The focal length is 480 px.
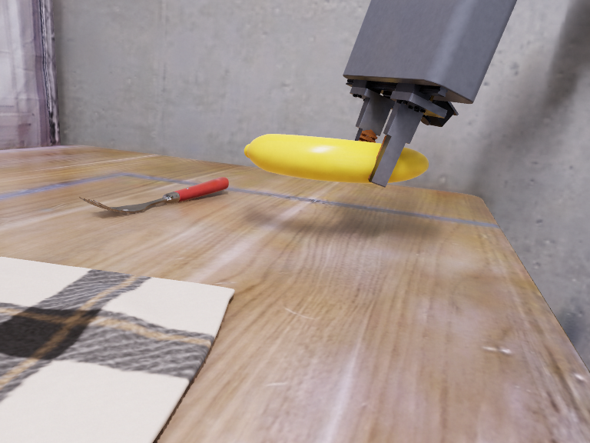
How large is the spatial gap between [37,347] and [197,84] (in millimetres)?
711

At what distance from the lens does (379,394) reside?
0.195 m

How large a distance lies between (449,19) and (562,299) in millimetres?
582

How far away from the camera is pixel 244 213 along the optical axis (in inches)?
19.09

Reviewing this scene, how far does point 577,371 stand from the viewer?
0.228 meters

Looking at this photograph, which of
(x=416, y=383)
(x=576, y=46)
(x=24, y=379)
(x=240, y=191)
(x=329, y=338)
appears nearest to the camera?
(x=24, y=379)

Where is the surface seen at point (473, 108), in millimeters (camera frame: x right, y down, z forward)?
(272, -171, 726)

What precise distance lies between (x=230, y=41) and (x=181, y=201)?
0.414m

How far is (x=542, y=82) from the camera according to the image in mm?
693

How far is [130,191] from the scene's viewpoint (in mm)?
541

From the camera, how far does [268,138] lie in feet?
1.300

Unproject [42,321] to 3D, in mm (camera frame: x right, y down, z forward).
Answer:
(-115, 45, 217)

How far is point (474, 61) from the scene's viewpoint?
1.090ft

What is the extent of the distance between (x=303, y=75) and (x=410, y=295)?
565 millimetres

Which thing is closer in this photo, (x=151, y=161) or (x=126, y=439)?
(x=126, y=439)

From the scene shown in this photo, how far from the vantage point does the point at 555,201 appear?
0.718 meters

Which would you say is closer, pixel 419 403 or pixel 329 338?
pixel 419 403
